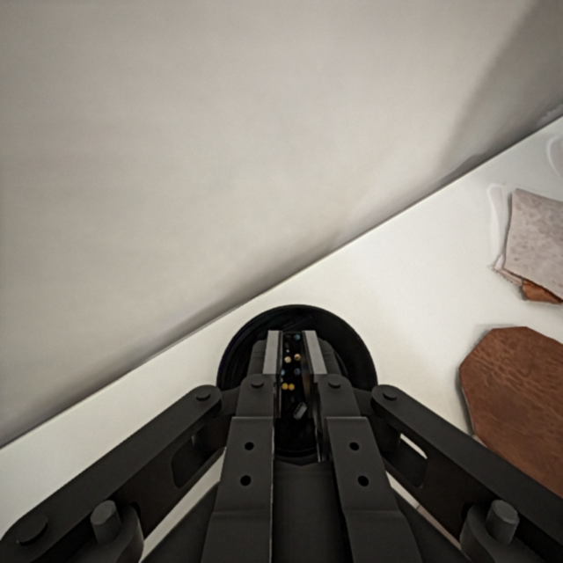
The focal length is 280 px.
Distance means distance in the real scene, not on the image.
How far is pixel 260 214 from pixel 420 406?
0.395ft

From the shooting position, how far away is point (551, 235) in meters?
0.27

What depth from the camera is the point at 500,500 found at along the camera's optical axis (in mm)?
66

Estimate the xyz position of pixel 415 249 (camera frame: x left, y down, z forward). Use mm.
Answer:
(-125, -30, 265)

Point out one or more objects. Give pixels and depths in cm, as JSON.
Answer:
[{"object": "offcut", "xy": [500, 261], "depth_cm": 25.6}]

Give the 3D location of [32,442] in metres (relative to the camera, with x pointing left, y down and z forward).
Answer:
(0.167, 0.109, 0.191)

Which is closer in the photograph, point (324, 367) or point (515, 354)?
point (324, 367)

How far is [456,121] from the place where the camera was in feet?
0.70

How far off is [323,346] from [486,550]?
0.272ft

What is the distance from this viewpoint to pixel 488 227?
10.93 inches

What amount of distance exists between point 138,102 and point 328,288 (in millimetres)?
190

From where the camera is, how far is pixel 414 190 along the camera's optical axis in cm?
27.1

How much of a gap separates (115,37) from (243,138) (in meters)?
0.05

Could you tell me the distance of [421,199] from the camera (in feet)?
0.97

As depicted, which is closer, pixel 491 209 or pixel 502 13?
pixel 502 13

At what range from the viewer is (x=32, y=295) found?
11.6 centimetres

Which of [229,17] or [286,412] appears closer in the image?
[229,17]

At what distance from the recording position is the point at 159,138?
9.8 cm
